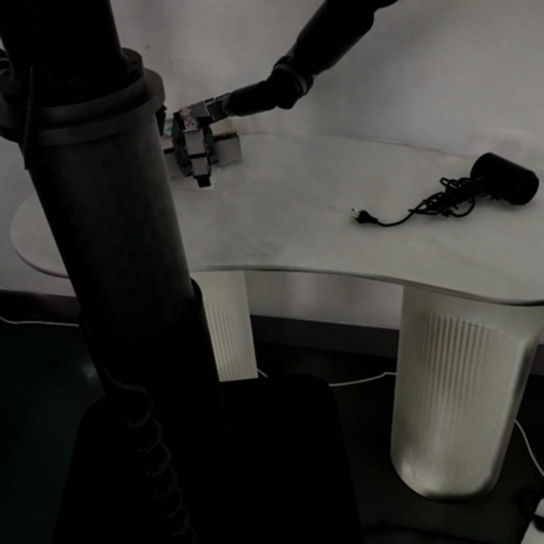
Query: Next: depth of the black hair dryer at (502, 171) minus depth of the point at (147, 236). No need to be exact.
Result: 50 cm
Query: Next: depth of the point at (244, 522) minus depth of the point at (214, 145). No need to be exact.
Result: -29 cm
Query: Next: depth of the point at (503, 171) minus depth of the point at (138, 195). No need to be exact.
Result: 53 cm
